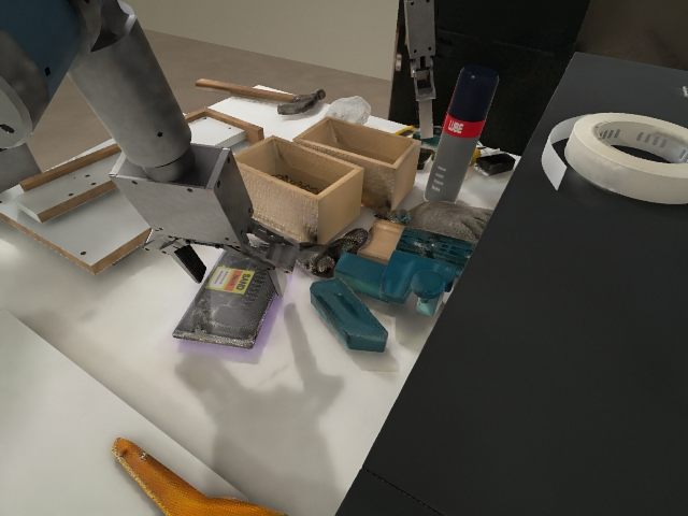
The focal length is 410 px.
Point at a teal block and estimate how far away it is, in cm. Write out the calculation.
Pixel: (354, 321)
Edges: (318, 281), (378, 352)
Span in the image = sqrt((378 - 318)**2 + (352 - 281)**2) = 93 px
True span ~ 10.6 cm
Depth = focal length * true span / span in the image = 410 * 10.6 / 93 = 46.7 cm
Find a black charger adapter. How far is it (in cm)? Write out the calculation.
Pixel: (495, 161)
Edges: (474, 168), (515, 161)
Span in the image = sqrt((515 - 474)**2 + (168 - 161)**2) = 42 px
True span ~ 7.1 cm
Depth = focal length * true span / span in the image = 410 * 7.1 / 42 = 69.3 cm
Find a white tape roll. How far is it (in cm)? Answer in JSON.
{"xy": [589, 134], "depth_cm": 35.3}
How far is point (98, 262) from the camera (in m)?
0.491
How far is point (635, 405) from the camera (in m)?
0.192
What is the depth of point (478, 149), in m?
0.761
